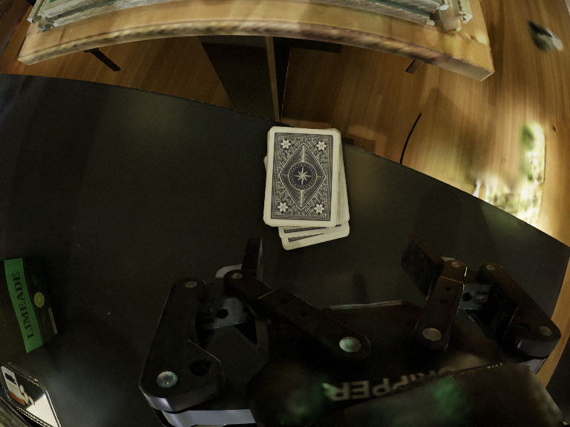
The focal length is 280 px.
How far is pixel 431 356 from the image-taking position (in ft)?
0.21

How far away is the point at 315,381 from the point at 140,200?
25.7 cm

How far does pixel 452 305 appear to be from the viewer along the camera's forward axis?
0.08 m

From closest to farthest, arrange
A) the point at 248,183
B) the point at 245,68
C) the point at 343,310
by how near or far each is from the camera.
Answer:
the point at 343,310 → the point at 248,183 → the point at 245,68

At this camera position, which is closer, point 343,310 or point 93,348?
point 343,310

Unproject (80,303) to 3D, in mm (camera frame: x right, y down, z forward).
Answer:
(-247, 109, 261)

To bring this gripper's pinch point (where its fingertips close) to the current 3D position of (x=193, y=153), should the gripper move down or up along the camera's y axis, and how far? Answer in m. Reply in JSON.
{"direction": "up", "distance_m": 0.076}

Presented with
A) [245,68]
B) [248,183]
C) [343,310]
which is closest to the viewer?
[343,310]

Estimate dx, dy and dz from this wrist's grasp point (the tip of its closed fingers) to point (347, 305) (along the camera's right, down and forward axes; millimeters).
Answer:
(-6, 16, -73)

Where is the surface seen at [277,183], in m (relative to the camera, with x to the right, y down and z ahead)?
(-0.007, -0.027, 0.246)

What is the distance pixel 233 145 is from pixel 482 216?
0.28 metres

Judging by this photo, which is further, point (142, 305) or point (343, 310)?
point (142, 305)

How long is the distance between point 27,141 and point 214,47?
297mm

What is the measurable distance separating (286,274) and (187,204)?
117mm

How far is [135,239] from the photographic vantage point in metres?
0.26

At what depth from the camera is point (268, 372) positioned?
0.223 feet

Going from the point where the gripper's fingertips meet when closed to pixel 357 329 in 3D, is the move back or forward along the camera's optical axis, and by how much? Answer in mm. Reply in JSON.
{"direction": "back", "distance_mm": 87}

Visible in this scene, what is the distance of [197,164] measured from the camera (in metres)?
0.26

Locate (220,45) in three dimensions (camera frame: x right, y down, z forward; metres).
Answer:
(-0.086, -0.224, 0.318)

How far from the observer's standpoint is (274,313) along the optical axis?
3.31 inches

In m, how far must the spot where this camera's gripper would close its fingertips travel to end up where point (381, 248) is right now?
0.11

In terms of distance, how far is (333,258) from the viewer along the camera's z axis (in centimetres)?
25.9

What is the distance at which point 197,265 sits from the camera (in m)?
0.26

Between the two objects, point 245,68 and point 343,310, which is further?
point 245,68

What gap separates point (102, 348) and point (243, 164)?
0.919 feet

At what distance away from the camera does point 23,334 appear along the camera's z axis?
0.651ft

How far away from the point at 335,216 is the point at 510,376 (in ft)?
0.71
